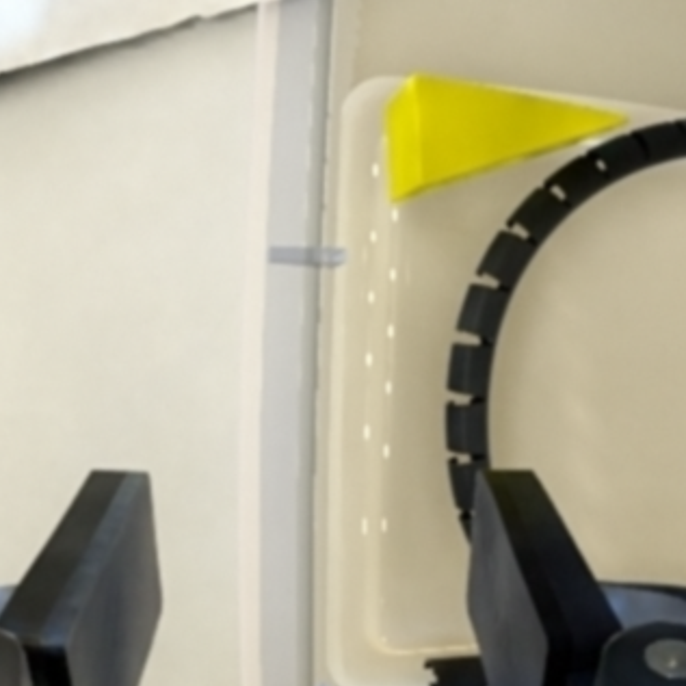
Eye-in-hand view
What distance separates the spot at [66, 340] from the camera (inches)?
7.2 inches
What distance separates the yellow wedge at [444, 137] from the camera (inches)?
6.2 inches
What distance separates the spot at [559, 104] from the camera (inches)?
6.4 inches
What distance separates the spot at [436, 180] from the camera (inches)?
6.3 inches
